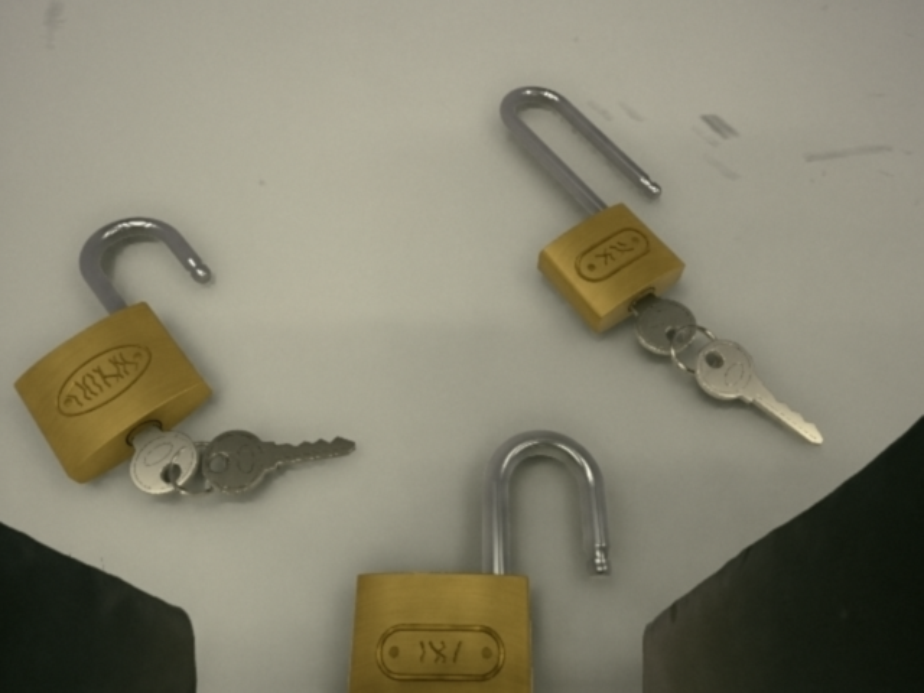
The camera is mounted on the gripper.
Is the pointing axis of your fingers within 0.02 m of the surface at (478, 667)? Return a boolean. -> false
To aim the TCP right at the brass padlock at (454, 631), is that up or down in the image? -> down
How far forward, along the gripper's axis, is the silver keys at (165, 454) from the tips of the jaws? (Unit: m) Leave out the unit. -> 0.071
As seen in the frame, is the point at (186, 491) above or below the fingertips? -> above
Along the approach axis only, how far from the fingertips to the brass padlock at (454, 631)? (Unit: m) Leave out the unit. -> 0.041
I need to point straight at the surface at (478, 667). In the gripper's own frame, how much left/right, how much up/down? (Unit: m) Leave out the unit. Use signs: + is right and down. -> (0.010, 0.035)
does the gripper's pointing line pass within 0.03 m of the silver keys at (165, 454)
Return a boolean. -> false
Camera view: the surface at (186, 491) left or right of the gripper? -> left
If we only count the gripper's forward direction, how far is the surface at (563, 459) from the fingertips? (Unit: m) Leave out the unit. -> 0.071
